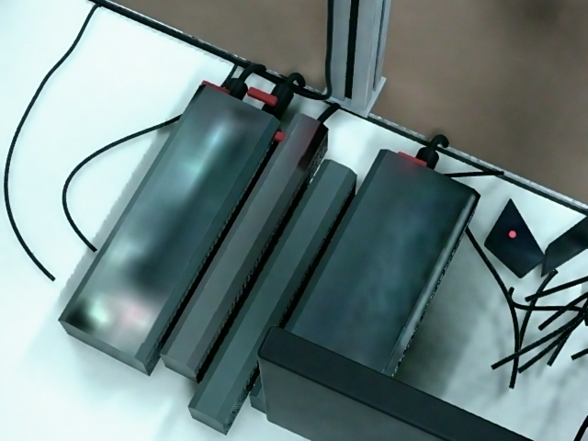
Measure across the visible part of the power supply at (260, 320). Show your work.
True size ≈ 27.6 cm
Endpoints: (205, 424), (343, 165)
Apparent size = √((343 − 205)² + (424 − 165)²) = 293 px
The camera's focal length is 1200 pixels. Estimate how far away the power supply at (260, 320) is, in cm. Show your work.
Depth = focal length × true size / apparent size = 1200 × 27.6 / 293 = 113.0 cm
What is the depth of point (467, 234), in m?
1.148
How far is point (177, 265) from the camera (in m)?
1.104
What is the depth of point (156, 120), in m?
1.221
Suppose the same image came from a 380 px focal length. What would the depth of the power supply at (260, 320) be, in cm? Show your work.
Depth = focal length × true size / apparent size = 380 × 27.6 / 293 = 35.8 cm
